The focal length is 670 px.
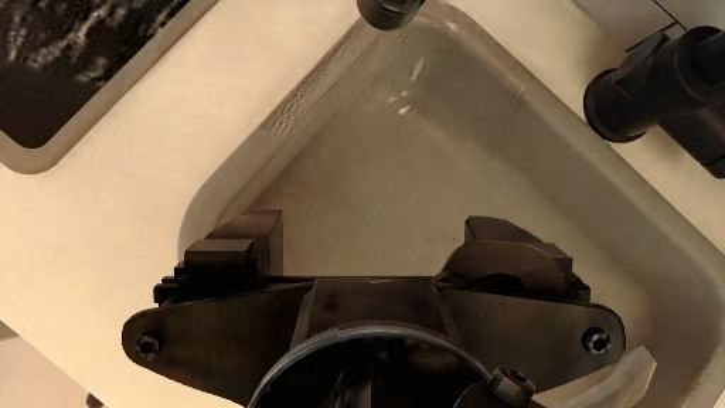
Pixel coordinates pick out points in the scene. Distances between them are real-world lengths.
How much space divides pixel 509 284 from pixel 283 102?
0.169 meters

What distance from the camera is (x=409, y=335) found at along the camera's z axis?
0.089 metres

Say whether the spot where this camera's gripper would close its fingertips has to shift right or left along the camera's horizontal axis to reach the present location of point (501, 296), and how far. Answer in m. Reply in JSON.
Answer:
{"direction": "right", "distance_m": 0.025}

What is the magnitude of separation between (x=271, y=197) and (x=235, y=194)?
0.062 m

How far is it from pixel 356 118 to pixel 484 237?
0.663 ft

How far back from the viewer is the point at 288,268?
1.140 feet

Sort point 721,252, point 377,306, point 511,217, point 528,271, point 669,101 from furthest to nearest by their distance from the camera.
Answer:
1. point 511,217
2. point 721,252
3. point 669,101
4. point 528,271
5. point 377,306

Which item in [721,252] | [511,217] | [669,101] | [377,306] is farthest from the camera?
[511,217]

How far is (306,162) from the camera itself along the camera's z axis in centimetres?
35.2

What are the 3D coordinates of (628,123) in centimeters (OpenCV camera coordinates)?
(12.1, -3.7, 30.6)

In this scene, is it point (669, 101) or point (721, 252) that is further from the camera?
point (721, 252)

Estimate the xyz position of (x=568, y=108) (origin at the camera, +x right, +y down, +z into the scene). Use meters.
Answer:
(0.098, -0.045, 0.319)

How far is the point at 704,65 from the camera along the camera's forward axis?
257mm

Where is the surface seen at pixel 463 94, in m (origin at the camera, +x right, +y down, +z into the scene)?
(0.052, -0.056, 0.342)

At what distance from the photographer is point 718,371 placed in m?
0.317

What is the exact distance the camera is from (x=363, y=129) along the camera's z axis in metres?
0.364

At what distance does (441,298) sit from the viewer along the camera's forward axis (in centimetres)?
12.9

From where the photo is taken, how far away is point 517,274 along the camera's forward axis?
0.468 feet

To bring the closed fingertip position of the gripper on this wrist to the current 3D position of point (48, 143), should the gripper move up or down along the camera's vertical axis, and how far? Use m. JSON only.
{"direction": "up", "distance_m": 0.038}

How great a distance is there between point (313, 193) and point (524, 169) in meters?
0.113

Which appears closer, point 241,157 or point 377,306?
point 377,306

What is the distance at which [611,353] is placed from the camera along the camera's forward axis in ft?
0.449

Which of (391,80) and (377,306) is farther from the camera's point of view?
(391,80)

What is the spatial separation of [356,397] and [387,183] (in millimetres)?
288

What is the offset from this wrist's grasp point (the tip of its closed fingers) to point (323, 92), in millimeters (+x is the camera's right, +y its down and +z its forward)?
(-20, -63, 95)

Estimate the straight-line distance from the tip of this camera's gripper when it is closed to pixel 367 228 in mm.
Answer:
158
